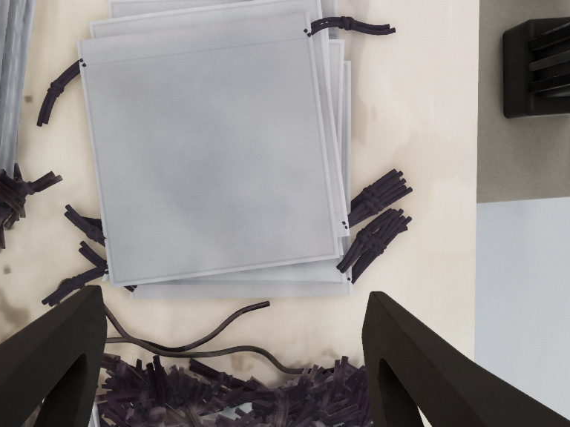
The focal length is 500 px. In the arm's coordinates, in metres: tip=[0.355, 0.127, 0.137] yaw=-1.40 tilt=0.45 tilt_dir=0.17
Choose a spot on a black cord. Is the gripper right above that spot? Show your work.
Black cord: at (155, 350)
Where the gripper would land: (241, 206)
Error right in the image ≈ -0.060 m
Error up in the image ≈ -0.108 m
Image right, in the arm's axes = (cos(yaw), sin(yaw)) = (cos(-1.40), sin(-1.40)) = (0.170, -0.985)
Image up, in the arm's axes = (-sin(yaw), cos(yaw)) = (0.985, 0.170)
Move = error right × image right + error up × image up = -0.060 × (0.170, -0.985) + (-0.108) × (0.985, 0.170) = (-0.117, 0.041) m
Target = tip + move = (0.355, 0.127) + (-0.117, 0.041) = (0.238, 0.168) m
Distance to move = √((-0.117)² + 0.041²) = 0.124 m
Lined up (within 0.02 m)? 0.124 ≥ 0.02, so no
